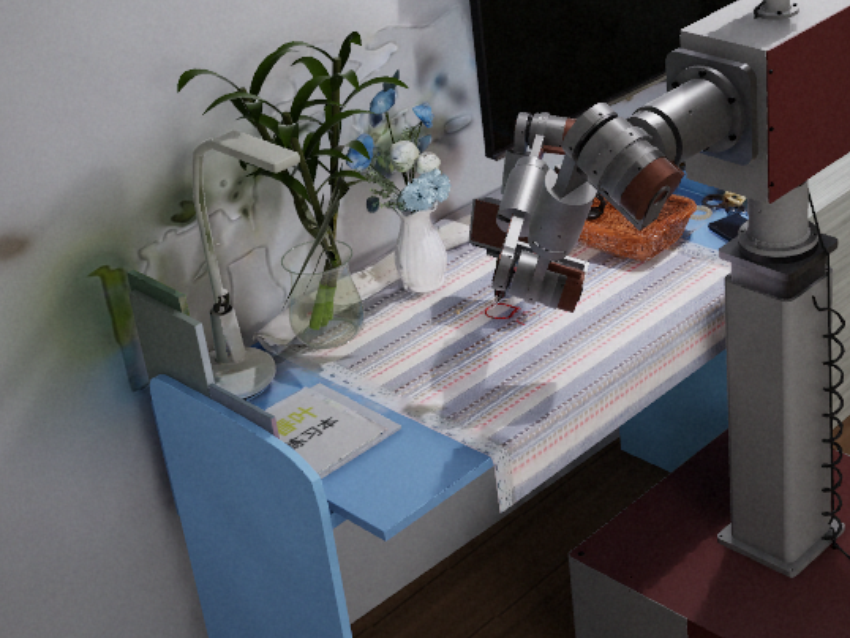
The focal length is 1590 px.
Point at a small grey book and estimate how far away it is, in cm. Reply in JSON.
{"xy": [242, 408], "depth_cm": 252.9}
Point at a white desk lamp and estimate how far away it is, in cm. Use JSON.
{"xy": [251, 378], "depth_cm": 274.5}
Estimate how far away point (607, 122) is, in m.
2.299
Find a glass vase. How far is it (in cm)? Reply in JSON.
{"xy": [334, 308], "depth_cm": 280.1}
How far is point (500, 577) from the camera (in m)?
3.437
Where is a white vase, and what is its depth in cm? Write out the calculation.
Position in the image: (419, 277)
Endpoints: (378, 91), (427, 291)
Size in pixels = √((427 - 378)² + (291 - 91)²) = 206 px
Real size ≈ 39.7 cm
Depth = focal length · real size / size in pixels = 1590 · 39.7 / 206 = 306.4 cm
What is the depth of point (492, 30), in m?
3.007
